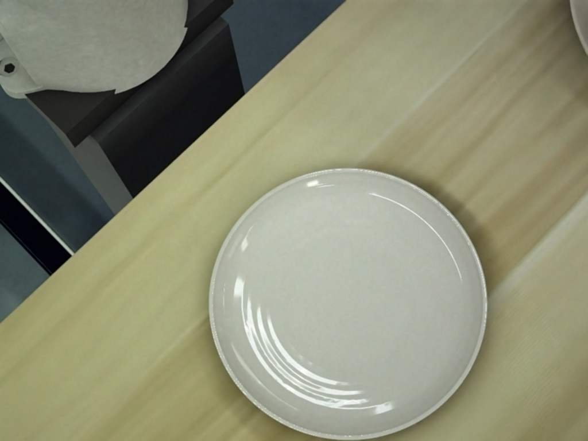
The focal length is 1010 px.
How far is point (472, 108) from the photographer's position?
0.765 m

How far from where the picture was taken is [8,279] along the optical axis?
4.873 ft

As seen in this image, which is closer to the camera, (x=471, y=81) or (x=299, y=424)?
(x=299, y=424)

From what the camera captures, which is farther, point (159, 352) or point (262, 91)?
point (262, 91)

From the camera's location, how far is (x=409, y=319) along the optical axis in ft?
2.339

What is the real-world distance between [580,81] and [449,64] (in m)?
0.099

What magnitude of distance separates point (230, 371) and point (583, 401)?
0.244 metres

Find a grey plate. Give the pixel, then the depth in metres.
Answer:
[372, 279], 0.723 metres

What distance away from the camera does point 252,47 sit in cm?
157.9

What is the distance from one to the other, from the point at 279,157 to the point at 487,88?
0.167m

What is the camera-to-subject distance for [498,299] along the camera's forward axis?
72.0 centimetres

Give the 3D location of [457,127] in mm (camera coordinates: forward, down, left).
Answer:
(761, -70, -123)

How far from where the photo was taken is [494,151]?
2.472ft

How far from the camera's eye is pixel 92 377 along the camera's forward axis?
2.355 ft

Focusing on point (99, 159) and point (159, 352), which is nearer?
point (159, 352)

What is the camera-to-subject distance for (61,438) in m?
0.706

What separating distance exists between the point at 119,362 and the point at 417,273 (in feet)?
0.726

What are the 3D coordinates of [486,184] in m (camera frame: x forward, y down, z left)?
(0.746, -0.026, -0.142)
